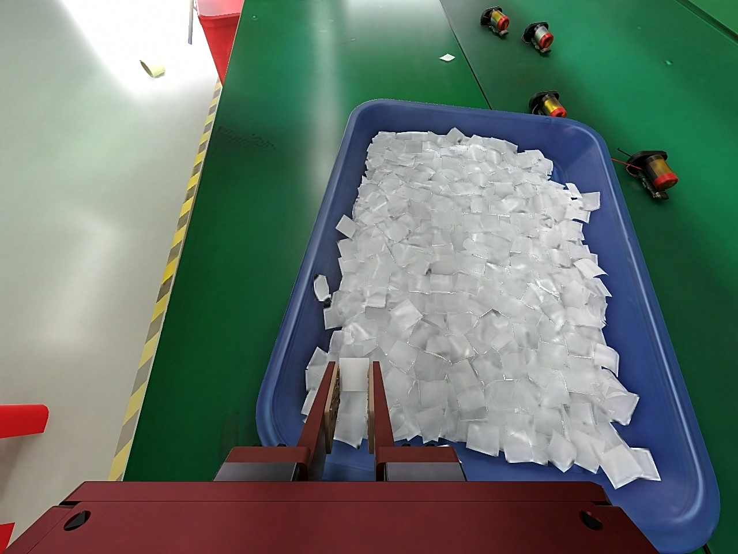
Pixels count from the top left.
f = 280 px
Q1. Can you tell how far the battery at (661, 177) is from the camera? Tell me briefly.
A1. Its depth is about 27.5 centimeters.

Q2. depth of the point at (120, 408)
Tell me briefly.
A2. Roughly 88.8 centimeters from the viewpoint.

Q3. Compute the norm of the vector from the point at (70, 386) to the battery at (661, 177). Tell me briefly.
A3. It comes to 147.1 centimeters.

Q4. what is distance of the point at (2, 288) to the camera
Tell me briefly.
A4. I'd say 107.3 centimeters.

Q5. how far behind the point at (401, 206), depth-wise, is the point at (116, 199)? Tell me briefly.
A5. Estimated 103.5 centimeters.

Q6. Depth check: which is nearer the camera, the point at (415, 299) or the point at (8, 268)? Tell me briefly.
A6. Closer: the point at (415, 299)

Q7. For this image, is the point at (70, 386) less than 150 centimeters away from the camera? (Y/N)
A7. Y

